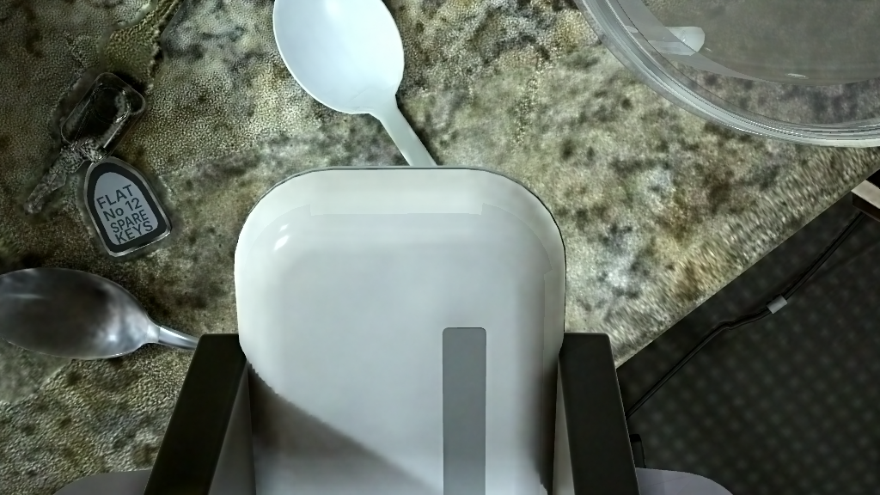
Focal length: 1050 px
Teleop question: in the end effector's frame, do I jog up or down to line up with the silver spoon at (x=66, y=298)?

down

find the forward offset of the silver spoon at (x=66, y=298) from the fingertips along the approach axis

about 20.2 cm

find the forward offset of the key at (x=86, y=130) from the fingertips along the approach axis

about 20.8 cm

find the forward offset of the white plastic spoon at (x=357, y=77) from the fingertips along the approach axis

about 22.1 cm

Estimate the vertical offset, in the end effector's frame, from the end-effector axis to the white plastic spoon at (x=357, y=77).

down: 3.0 cm

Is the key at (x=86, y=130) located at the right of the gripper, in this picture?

no

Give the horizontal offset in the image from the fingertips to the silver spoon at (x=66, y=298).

left: 13.0 cm

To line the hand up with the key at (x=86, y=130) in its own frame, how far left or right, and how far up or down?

left: 11.5 cm, then down: 4.4 cm

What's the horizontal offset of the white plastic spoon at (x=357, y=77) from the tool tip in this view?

left: 2.3 cm

